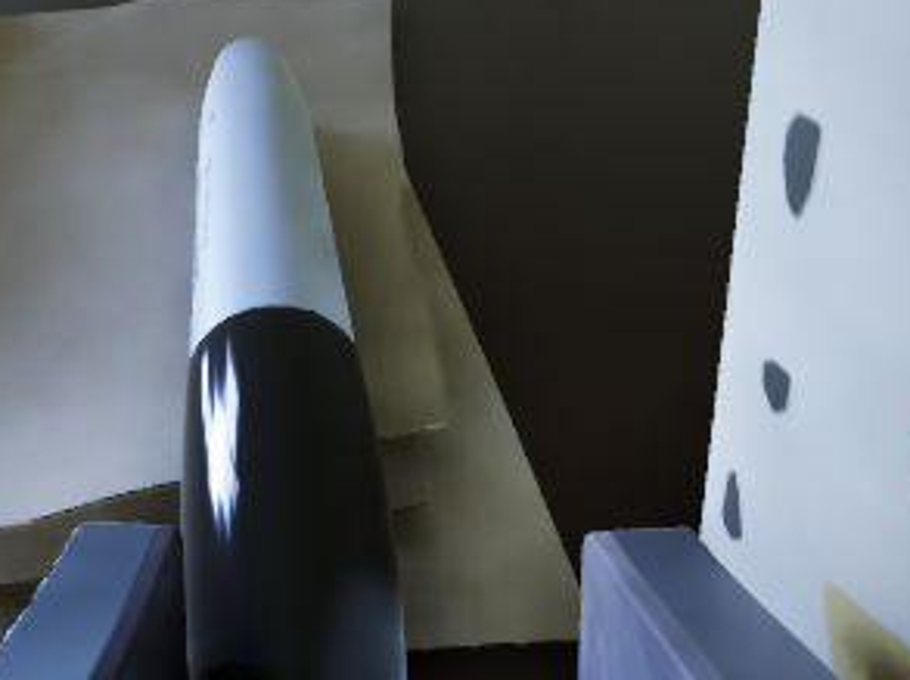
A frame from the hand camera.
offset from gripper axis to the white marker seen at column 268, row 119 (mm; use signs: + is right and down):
-13, -40
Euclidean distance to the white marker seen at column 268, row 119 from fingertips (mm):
85
